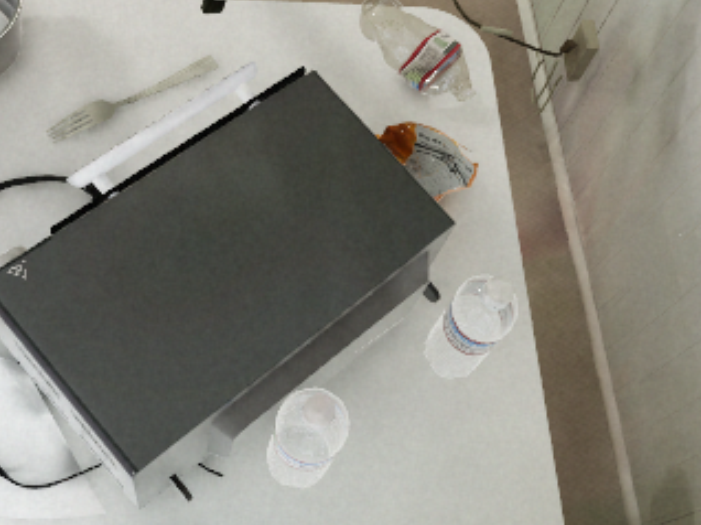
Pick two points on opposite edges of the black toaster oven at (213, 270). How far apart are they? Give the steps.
Actual span ≈ 36.0 cm
Edge pixels: (51, 401), (377, 139)
Span in pixels = √((377 - 51)² + (401 - 139)²) = 418 px
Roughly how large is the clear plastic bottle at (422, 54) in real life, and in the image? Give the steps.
Actual span ≈ 17.0 cm
Edge pixels: (359, 9), (475, 93)
Span in pixels = √((475 - 359)² + (93 - 9)²) = 143 px
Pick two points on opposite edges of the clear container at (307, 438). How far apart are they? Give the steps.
Actual span ≈ 5.9 cm
Edge pixels: (276, 423), (337, 453)
Span in pixels = √((337 - 276)² + (453 - 423)²) = 68 px
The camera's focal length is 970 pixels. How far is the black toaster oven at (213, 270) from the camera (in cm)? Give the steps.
Depth = focal length · actual span / span in pixels = 970 · 36.0 / 418 = 83.5 cm
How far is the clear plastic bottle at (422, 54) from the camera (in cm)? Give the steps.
Depth = focal length · actual span / span in pixels = 970 · 17.0 / 143 = 115.3 cm
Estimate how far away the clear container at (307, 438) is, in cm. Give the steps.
Depth = focal length · actual span / span in pixels = 970 · 5.9 / 68 = 84.2 cm
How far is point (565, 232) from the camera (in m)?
2.015
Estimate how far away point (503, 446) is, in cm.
102.5
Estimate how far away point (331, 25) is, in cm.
118.8
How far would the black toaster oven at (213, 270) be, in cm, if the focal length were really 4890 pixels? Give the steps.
Depth = focal length · actual span / span in pixels = 4890 · 36.0 / 418 = 421.1 cm
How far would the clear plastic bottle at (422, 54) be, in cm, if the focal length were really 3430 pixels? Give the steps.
Depth = focal length · actual span / span in pixels = 3430 · 17.0 / 143 = 407.8 cm
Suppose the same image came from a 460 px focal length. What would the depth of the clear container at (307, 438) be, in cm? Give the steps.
Depth = focal length · actual span / span in pixels = 460 · 5.9 / 68 = 39.9 cm
